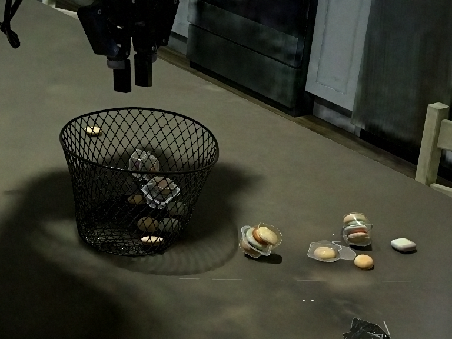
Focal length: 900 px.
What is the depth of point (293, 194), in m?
1.124
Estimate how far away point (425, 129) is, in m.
1.360
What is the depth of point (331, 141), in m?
1.300
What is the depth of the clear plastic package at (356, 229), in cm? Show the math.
True size: about 3.6 cm
Edges: (355, 245), (358, 213)
Size in the image = sqrt((358 - 355)^2 + (245 - 213)^2) = 32 px
Depth = focal length * true size / size in the image = 900 * 3.6 / 32 = 101.2 cm
